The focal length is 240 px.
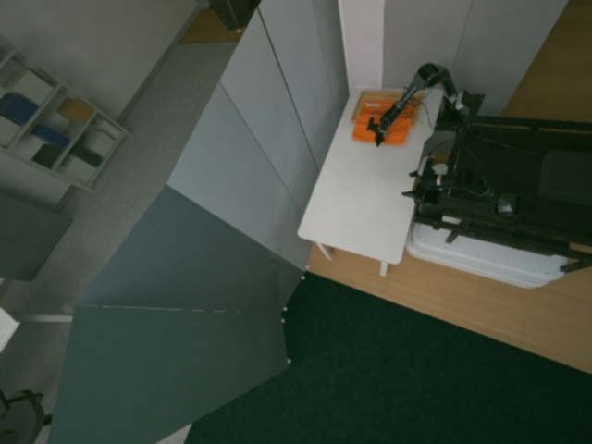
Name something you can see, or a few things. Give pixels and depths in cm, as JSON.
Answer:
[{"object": "wooden tray", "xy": [369, 95], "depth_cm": 170.8}]

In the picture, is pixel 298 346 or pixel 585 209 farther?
pixel 298 346

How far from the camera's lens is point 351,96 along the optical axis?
5.781ft

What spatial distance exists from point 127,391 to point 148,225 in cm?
49.1

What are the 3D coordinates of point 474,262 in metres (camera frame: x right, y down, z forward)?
(1.131, 0.254, 1.535)

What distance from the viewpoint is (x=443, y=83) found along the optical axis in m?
1.17

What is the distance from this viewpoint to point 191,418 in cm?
89.6

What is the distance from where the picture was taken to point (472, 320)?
167.9 cm

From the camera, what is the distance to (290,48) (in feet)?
3.96

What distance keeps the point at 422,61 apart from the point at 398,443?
7.838 ft

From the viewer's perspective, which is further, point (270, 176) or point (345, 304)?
point (345, 304)

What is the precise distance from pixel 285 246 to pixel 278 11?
1.22 meters

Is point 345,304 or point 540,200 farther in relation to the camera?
point 345,304

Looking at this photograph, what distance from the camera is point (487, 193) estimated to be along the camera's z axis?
0.93 meters

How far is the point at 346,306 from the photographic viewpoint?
1.94 metres

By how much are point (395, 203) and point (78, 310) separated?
1397 mm

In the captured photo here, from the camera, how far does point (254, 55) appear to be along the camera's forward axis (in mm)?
995

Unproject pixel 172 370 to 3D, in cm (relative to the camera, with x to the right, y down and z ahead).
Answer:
(-44.7, 53.8, 88.0)
